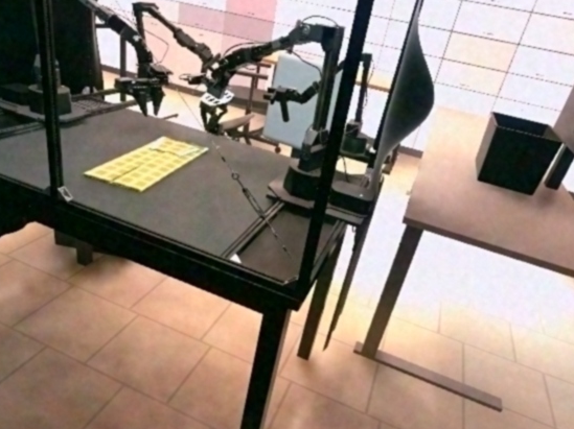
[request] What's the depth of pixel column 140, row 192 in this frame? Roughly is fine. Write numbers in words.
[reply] forty-four inches
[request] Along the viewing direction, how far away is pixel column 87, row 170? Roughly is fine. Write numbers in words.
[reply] forty-six inches
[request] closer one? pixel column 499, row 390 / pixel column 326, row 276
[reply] pixel column 326, row 276
